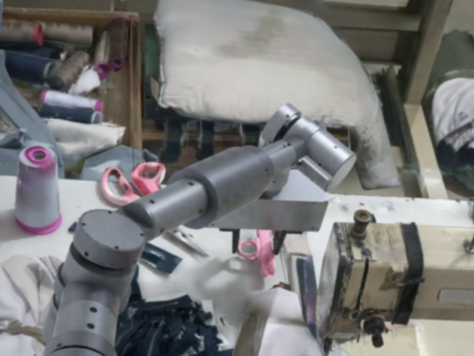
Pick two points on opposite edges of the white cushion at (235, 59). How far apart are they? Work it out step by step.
Real span ≈ 49.0 cm
Opposite edges: (154, 26), (383, 119)
Span in the image = √((383 − 154)² + (119 − 26)²) = 247 px
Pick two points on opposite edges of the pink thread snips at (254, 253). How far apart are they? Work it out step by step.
Real span ≈ 5.0 cm
Opposite edges: (236, 253), (273, 253)
Span in the image = 273 − 236 = 37 px
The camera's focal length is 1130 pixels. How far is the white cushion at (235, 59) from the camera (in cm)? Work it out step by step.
Depth = focal length × real span ÷ span in the image = 1130 × 49.0 ÷ 247 = 224.2 cm
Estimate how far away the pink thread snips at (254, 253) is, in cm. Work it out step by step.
Depth = focal length × real span ÷ span in the image = 1130 × 5.0 ÷ 37 = 152.7 cm
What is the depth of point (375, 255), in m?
1.280
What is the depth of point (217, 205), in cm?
105.3
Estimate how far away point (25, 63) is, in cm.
216.0
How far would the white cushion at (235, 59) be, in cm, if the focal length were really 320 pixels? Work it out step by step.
Depth = focal length × real span ÷ span in the image = 320 × 49.0 ÷ 247 = 63.5 cm
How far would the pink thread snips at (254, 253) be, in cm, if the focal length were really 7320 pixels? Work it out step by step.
Depth = focal length × real span ÷ span in the image = 7320 × 5.0 ÷ 37 = 989.2 cm
